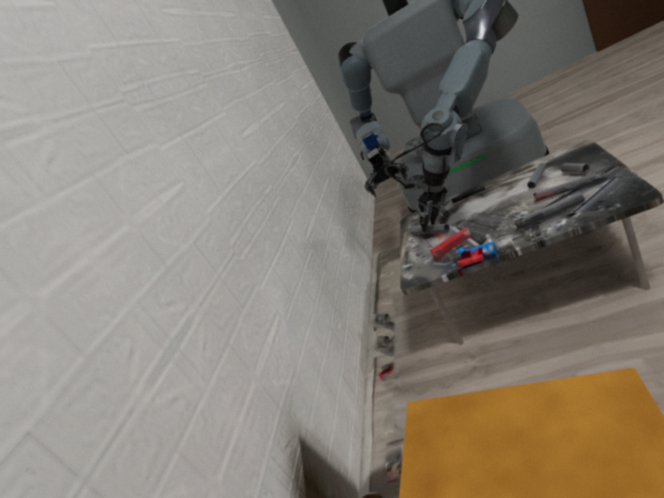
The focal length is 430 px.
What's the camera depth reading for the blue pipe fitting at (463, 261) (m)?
0.988
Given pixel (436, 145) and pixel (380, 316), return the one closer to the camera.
pixel (436, 145)
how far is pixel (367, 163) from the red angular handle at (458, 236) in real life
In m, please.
1.760
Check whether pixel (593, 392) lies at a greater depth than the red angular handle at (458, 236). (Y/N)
N
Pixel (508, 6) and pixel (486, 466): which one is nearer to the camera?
pixel (486, 466)
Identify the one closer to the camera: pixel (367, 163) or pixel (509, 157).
pixel (509, 157)
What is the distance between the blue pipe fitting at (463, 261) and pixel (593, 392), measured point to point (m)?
0.438
